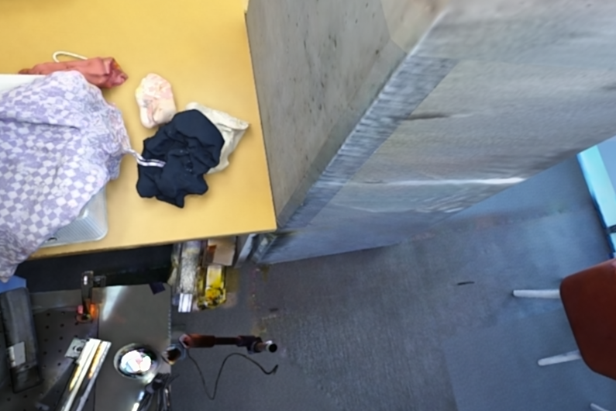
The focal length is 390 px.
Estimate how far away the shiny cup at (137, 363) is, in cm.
78.0
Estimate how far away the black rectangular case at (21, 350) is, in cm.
76.5
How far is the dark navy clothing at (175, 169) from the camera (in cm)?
106.7
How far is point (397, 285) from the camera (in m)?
2.061
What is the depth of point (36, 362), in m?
0.772
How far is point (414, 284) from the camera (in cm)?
210.0
